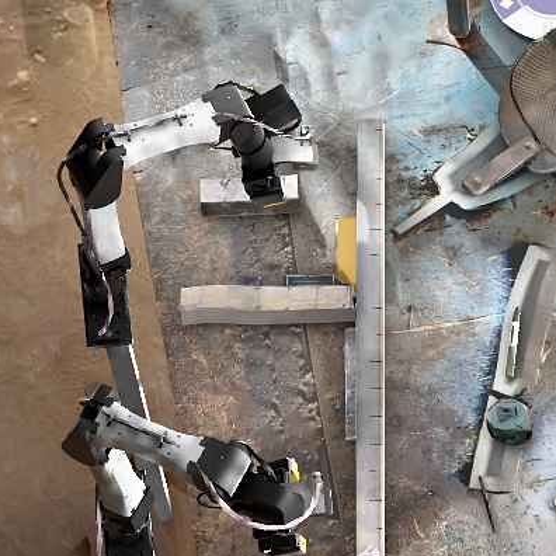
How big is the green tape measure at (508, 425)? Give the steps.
True size ≈ 8.1 cm
Edge pixels: (508, 398), (508, 445)
Size in pixels = 445 − 398 = 47 px
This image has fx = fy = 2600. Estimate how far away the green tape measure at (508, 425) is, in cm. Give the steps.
Depth = focal length × true size / size in pixels = 2600 × 8.1 / 47 = 448.1 cm
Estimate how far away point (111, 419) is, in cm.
394.7
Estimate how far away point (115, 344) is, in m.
4.550
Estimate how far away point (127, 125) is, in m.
4.221
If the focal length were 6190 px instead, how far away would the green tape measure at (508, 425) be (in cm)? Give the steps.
Depth = focal length × true size / size in pixels = 6190 × 8.1 / 47 = 1066.8 cm
